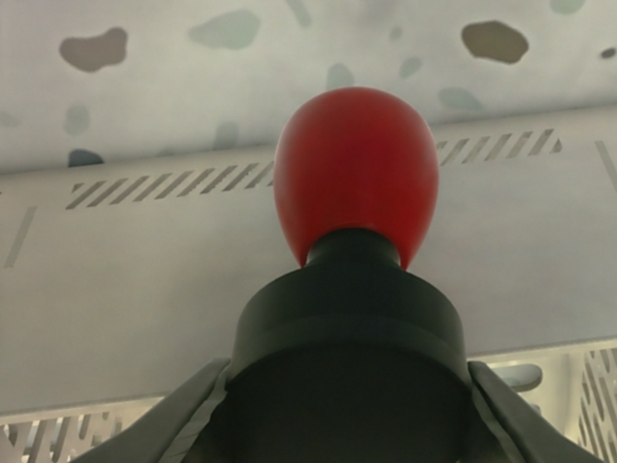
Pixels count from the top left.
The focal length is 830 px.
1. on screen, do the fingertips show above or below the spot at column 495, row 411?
The fingertips appear above the spot at column 495, row 411 in the image.
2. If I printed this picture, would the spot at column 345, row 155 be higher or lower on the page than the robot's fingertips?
The spot at column 345, row 155 is higher in the picture.
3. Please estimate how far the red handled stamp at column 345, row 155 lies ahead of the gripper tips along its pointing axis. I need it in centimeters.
Around 3.5 centimeters forward.
